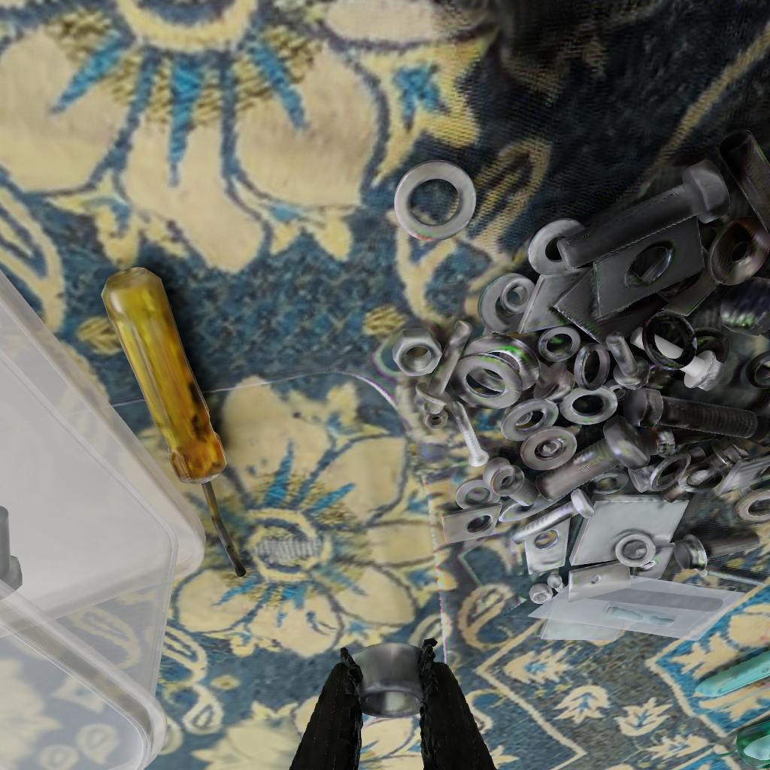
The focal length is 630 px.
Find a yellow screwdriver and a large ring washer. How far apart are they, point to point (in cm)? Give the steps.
Yellow screwdriver: at (153, 362), depth: about 19.7 cm
Large ring washer: at (435, 168), depth: about 18.0 cm
Offset in the image plane: about 10.2 cm
Depth offset = 19.7 - 18.0 = 1.7 cm
Distance = sqrt(offset in the image plane^2 + depth offset^2) = sqrt(10.2^2 + 1.7^2) = 10.3 cm
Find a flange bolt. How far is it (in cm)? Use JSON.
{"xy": [629, 372], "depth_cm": 21.7}
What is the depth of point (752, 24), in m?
0.165
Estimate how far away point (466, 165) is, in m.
0.182
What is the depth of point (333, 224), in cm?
19.1
